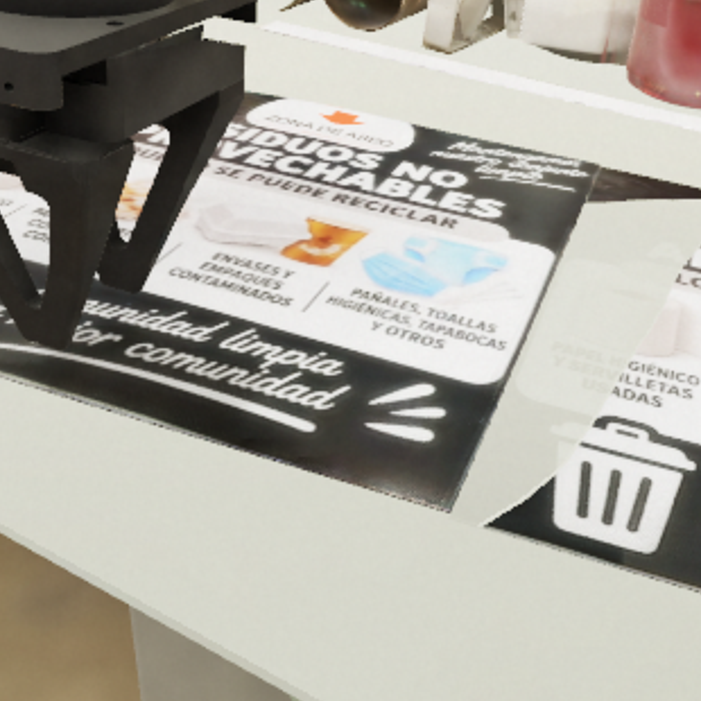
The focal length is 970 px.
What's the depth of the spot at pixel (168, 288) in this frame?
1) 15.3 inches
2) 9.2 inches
1

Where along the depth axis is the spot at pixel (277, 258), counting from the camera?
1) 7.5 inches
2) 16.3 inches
2

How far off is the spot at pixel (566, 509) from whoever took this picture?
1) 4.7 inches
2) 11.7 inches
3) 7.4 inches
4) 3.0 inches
2

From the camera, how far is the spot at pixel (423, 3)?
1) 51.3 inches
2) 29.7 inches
2

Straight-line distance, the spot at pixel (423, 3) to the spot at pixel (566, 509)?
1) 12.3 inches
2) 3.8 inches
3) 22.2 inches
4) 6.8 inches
3

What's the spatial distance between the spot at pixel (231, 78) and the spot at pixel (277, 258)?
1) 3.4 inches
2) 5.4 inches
2

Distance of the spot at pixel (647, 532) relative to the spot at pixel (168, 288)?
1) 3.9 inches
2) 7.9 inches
2

